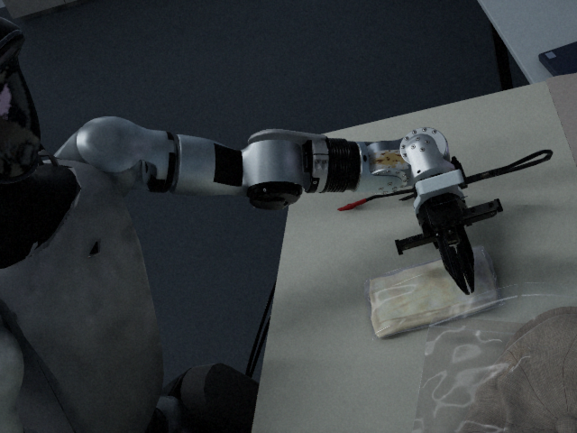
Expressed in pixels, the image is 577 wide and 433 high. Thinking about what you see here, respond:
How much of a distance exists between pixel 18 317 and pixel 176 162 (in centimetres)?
26.4

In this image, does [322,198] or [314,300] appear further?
[322,198]

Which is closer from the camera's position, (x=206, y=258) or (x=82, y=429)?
(x=82, y=429)

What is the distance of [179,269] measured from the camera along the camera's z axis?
7.746ft

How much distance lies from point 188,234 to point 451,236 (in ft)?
5.674

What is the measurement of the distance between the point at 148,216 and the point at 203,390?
172.8cm

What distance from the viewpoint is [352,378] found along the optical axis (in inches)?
31.67

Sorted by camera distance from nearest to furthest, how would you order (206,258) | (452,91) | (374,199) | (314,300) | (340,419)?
(340,419)
(314,300)
(374,199)
(206,258)
(452,91)

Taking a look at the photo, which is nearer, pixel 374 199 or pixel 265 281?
pixel 374 199

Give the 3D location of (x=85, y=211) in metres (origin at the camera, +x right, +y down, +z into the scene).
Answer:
(-0.189, -0.005, 0.703)

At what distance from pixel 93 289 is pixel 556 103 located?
72.0cm

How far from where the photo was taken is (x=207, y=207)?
101.55 inches

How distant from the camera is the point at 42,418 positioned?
28.00 inches

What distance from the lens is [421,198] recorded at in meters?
0.835

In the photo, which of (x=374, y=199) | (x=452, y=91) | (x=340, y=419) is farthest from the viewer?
(x=452, y=91)

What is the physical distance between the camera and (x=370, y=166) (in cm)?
87.3

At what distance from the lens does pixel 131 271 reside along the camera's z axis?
0.747 meters

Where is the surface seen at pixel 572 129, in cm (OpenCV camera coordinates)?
(38.5, -11.8, 101.4)

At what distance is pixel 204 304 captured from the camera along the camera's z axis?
219.3cm

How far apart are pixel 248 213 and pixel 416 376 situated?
172.8cm

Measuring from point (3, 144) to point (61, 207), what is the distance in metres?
0.095

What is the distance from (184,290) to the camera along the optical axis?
2.270m

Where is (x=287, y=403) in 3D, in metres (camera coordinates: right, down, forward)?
(-0.001, 0.201, 0.807)
